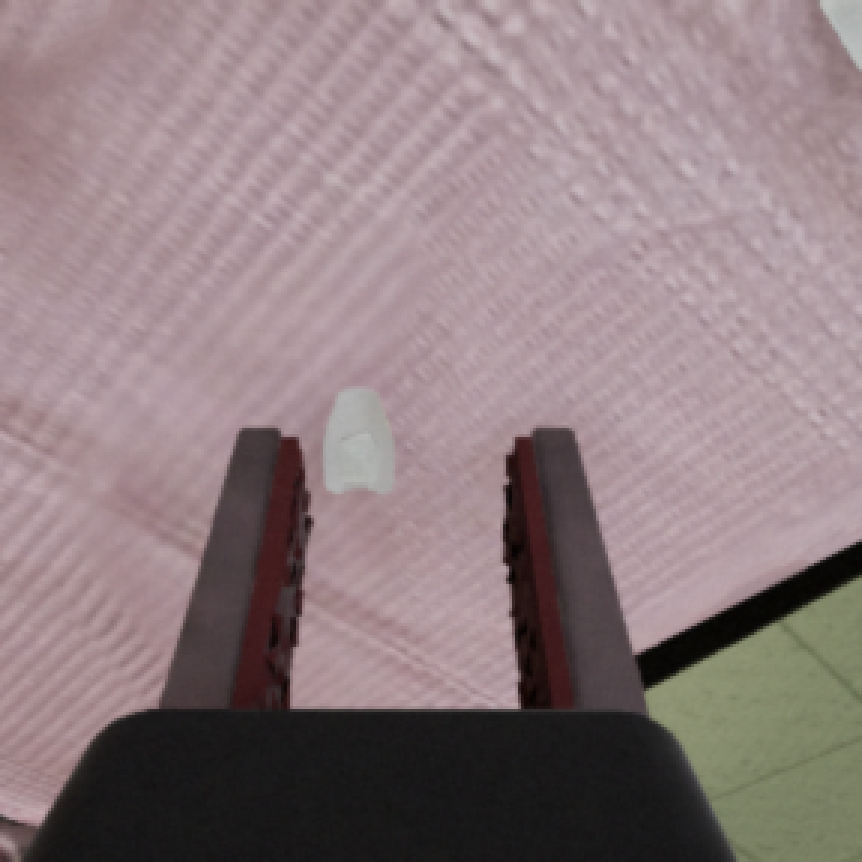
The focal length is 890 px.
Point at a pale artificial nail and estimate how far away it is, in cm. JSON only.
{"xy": [351, 420], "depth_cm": 13.2}
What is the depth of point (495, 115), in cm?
10.6
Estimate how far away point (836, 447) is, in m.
0.139
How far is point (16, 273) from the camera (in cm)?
11.9
